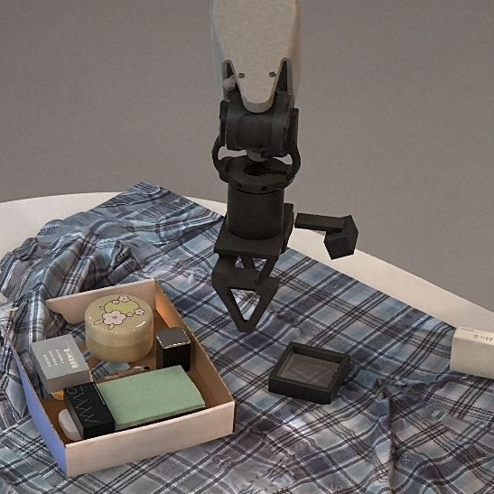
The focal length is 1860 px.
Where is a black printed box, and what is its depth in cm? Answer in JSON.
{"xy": [88, 395], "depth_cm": 191.8}
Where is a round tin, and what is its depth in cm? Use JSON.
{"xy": [111, 357], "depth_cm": 201.2}
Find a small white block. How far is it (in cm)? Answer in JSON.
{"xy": [486, 346], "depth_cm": 200.5}
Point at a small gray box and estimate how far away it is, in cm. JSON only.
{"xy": [62, 363], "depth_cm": 194.9}
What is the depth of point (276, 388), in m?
1.988
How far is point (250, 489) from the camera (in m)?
1.864
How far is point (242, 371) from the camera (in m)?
2.022
